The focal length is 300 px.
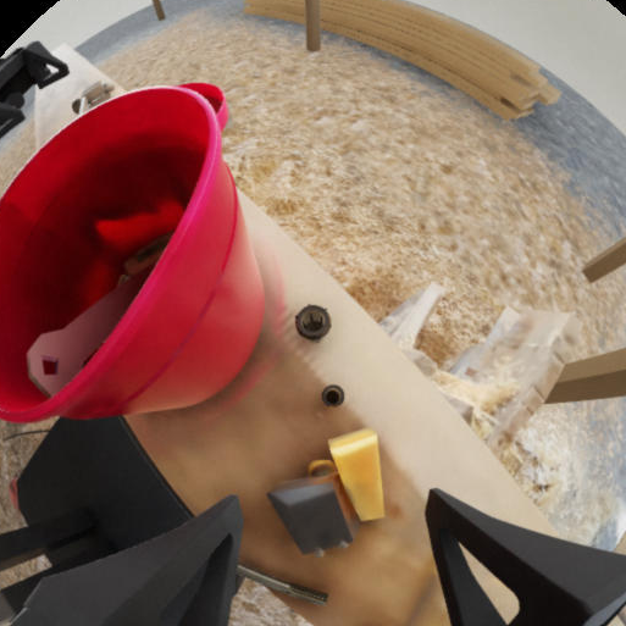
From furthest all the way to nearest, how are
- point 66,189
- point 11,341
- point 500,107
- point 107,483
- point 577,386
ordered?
point 500,107 > point 107,483 > point 577,386 > point 66,189 > point 11,341

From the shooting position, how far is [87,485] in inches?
20.01

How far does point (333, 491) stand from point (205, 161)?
0.12 meters

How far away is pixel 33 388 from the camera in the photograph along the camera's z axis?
75mm

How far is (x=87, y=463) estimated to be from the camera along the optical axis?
1.726 feet

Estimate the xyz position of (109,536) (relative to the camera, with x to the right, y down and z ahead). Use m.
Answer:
(-0.509, 0.514, 0.467)

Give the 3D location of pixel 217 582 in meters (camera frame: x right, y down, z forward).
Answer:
(-0.032, 0.082, 0.063)

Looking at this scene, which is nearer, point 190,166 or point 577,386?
point 190,166

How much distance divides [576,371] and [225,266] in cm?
74.3

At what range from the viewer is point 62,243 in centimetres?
11.3

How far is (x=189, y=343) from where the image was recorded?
75 mm

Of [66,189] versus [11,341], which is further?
[66,189]

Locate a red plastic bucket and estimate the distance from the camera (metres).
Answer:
[170, 147], 0.105 metres

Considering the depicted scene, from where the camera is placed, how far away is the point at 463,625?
0.04 m

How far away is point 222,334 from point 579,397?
0.76 metres

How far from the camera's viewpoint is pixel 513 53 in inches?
35.36

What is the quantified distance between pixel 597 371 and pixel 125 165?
0.74m

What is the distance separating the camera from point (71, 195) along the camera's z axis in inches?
4.11
